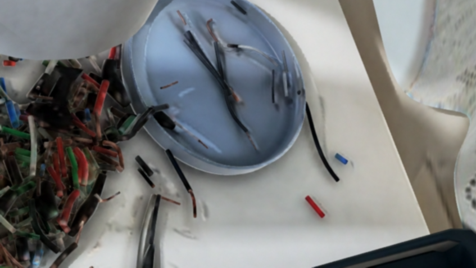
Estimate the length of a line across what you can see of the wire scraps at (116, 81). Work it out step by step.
Physical size: about 3.5 cm
Edges: (107, 58), (127, 107)
Size in the image = sqrt((127 - 107)^2 + (107 - 58)^2) = 53 px
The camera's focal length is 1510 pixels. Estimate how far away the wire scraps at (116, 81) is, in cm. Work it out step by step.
Depth = focal length * physical size / size in the image = 1510 * 3.5 / 53 = 99.7 cm
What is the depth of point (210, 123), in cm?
101.0
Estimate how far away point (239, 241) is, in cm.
98.5
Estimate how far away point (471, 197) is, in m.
1.033
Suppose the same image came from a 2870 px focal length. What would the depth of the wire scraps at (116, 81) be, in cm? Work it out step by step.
Depth = focal length * physical size / size in the image = 2870 * 3.5 / 53 = 189.5 cm
